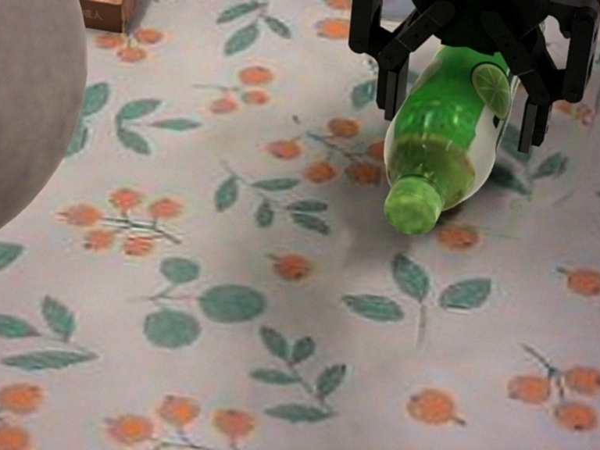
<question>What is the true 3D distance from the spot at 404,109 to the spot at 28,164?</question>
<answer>20.3in</answer>
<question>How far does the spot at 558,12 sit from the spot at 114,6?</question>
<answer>12.1in</answer>
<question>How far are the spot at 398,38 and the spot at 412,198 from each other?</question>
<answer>4.0in</answer>
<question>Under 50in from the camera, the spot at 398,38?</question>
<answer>Yes</answer>
